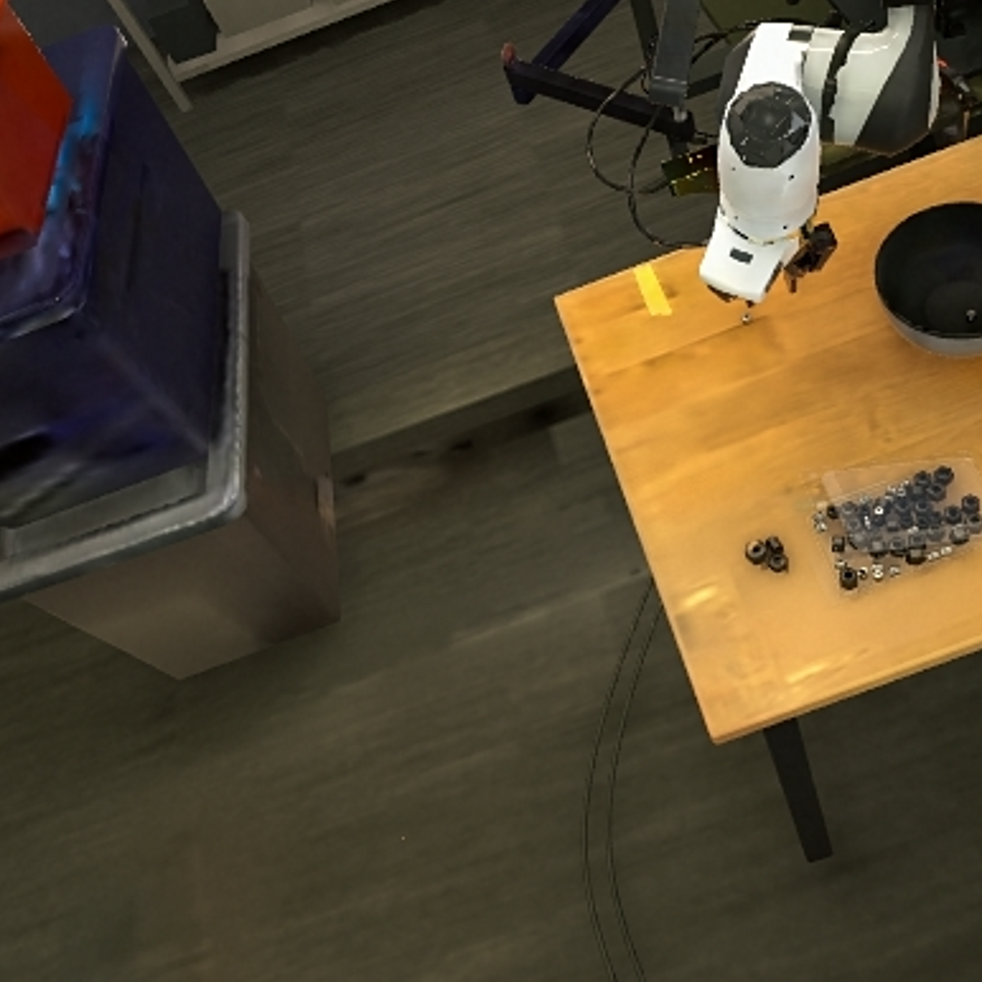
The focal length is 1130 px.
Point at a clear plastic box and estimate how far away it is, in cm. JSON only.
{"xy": [929, 512], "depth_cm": 107.2}
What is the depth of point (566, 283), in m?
2.466
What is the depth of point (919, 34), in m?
0.938
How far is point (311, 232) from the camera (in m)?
2.785
